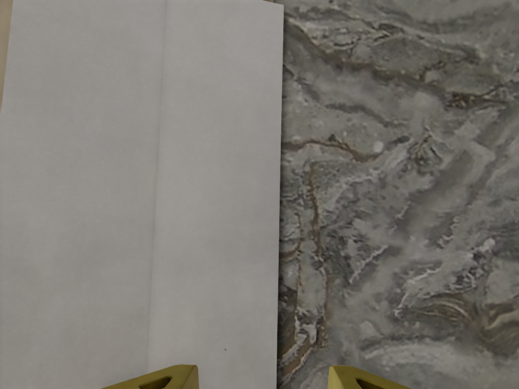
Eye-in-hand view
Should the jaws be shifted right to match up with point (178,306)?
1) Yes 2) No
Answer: 2) No
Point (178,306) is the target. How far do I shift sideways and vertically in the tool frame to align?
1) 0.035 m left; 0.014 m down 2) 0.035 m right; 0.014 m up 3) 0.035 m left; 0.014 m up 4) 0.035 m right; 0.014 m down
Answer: 1) 0.035 m left; 0.014 m down
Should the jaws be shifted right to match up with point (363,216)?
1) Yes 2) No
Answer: 1) Yes
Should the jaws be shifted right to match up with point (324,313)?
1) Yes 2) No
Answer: 1) Yes
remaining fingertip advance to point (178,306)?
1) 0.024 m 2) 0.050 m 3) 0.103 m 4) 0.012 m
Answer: 2) 0.050 m
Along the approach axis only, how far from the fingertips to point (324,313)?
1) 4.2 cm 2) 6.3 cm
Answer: 2) 6.3 cm
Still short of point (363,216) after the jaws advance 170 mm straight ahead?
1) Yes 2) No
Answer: 2) No
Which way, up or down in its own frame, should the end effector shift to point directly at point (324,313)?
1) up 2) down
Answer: 2) down
